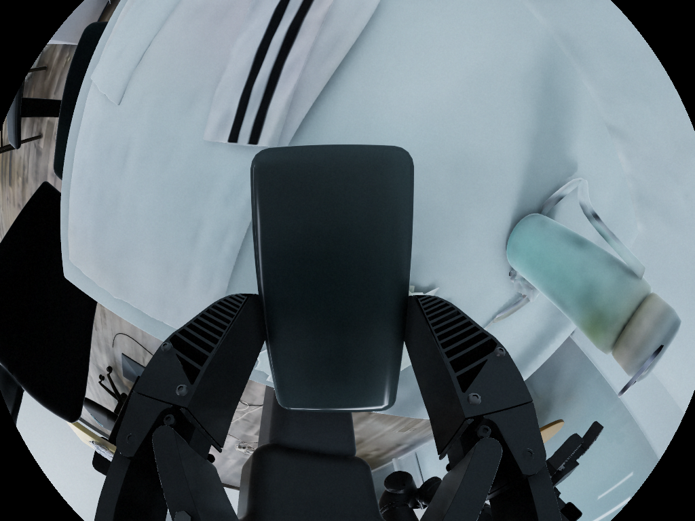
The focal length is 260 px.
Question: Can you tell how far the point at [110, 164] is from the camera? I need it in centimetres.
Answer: Its depth is about 16.1 cm.

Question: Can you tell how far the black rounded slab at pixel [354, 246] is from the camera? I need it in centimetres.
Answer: Its depth is about 9.6 cm.

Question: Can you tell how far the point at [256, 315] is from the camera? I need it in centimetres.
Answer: Its depth is about 10.3 cm.

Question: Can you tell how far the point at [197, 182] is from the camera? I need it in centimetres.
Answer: Its depth is about 18.6 cm.

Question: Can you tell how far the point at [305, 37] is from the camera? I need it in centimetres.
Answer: Its depth is about 14.0 cm.

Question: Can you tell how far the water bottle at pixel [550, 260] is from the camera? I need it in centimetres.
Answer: Its depth is about 19.4 cm.

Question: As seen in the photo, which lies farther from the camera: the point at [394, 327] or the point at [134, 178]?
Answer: The point at [134, 178] is deeper.

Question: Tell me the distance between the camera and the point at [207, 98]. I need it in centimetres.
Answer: Looks like 15.5 cm.

